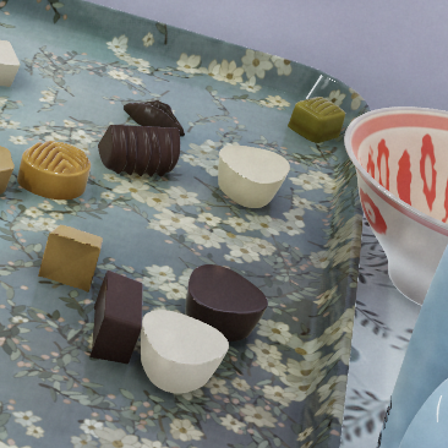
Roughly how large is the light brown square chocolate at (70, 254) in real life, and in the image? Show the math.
Actual size ~ 2.2 cm
Edges: (63, 283), (78, 230)
Apparent size = sqrt((78 - 63)**2 + (283 - 230)**2) = 55 px
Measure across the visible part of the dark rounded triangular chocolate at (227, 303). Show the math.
Actual size ~ 3.2 cm
Edges: (188, 280), (258, 322)
Apparent size = sqrt((258 - 188)**2 + (322 - 280)**2) = 82 px
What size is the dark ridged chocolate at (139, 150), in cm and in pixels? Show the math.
Actual size ~ 3.8 cm
Edges: (97, 148), (179, 153)
Apparent size = sqrt((179 - 97)**2 + (153 - 148)**2) = 82 px
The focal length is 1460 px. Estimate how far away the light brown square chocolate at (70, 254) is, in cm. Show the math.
Distance = focal length * actual size / apparent size = 1460 * 2.2 / 55 = 58.4 cm
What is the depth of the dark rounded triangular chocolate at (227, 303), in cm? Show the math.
Distance = focal length * actual size / apparent size = 1460 * 3.2 / 82 = 57.0 cm
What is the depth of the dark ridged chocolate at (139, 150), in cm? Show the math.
Distance = focal length * actual size / apparent size = 1460 * 3.8 / 82 = 67.7 cm
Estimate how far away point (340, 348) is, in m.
0.569
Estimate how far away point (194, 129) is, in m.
0.738
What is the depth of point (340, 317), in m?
0.592
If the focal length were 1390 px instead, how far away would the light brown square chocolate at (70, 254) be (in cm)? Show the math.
Distance = focal length * actual size / apparent size = 1390 * 2.2 / 55 = 55.6 cm
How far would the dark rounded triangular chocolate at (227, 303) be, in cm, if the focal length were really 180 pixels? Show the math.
Distance = focal length * actual size / apparent size = 180 * 3.2 / 82 = 7.0 cm
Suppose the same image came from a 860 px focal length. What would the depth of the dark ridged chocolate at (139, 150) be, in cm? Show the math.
Distance = focal length * actual size / apparent size = 860 * 3.8 / 82 = 39.9 cm
